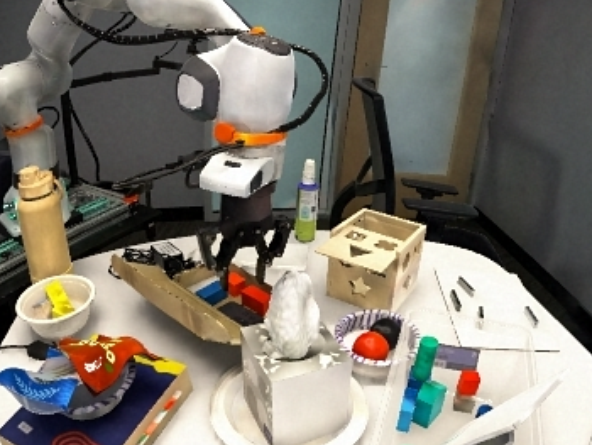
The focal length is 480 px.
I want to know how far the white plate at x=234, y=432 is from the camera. 23.4 inches.
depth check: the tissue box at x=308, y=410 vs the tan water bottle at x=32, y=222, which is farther The tan water bottle.
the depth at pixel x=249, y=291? 35.0 inches.
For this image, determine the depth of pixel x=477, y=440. 17.1 inches.
